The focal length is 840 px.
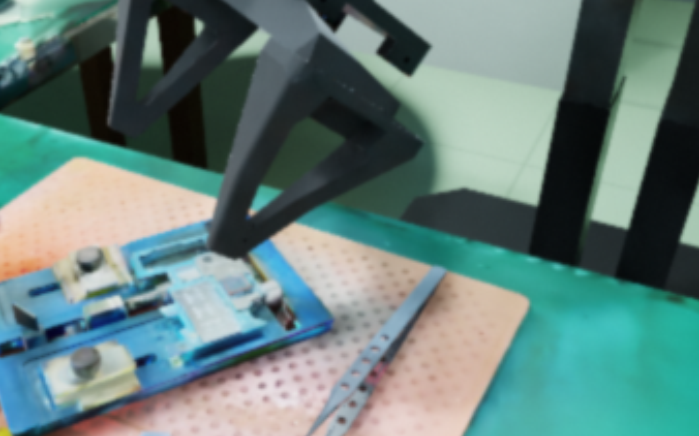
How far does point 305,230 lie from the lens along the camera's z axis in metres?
0.403

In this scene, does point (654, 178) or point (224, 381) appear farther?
point (654, 178)

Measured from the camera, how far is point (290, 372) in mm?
324

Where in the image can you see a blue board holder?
(145, 277)

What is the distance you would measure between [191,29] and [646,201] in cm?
85.1

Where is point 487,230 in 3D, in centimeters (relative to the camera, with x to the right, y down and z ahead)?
(20.3, 1.9, 125.7)

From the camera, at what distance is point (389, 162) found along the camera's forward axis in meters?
0.292

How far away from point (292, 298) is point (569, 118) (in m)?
0.571

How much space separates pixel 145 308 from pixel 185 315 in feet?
0.114

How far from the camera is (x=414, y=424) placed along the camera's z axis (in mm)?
305

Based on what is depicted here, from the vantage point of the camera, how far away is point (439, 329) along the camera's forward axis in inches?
13.69

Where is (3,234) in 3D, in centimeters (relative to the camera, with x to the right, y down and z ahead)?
(-16.7, 0.8, 39.3)

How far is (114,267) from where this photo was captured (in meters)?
0.357

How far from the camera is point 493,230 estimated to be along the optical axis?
4.127 ft

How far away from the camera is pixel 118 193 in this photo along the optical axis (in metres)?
0.425

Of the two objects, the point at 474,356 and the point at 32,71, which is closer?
the point at 474,356

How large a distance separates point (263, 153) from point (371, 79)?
0.041 metres

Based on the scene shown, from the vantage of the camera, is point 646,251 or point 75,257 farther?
point 646,251
